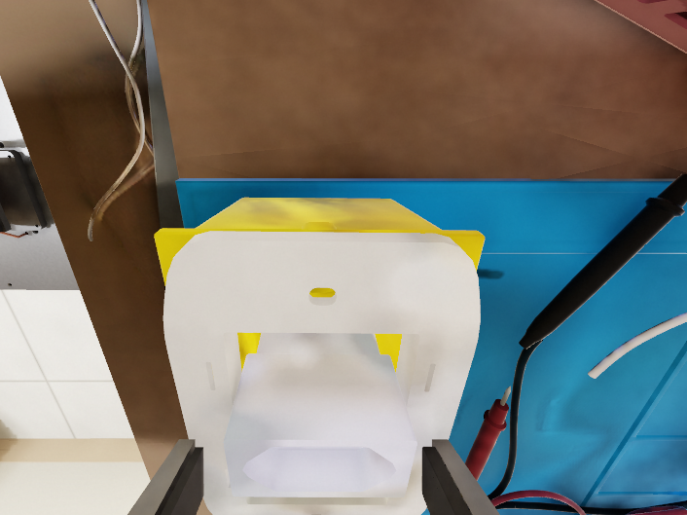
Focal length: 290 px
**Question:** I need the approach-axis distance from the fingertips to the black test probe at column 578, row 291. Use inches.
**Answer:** About 1.6 inches, forward only.

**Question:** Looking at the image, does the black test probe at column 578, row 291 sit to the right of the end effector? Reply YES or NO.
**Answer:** YES.

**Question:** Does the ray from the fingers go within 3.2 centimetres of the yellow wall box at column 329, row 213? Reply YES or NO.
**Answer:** NO.

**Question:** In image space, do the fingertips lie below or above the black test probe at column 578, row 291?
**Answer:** In the shot, the fingertips are below the black test probe at column 578, row 291.

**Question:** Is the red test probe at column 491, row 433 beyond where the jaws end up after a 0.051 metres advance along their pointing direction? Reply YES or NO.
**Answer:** YES.

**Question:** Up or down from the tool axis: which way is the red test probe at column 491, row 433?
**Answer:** To aim directly at the red test probe at column 491, row 433, the end effector must shift, in its own frame, down.

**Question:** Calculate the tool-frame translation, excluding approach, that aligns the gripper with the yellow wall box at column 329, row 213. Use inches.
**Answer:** It's 0.2 inches to the right and 2.5 inches up.

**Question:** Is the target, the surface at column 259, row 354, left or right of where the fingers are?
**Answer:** Looks like left.

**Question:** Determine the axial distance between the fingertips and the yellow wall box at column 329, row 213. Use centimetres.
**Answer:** Something like 1.2 centimetres.

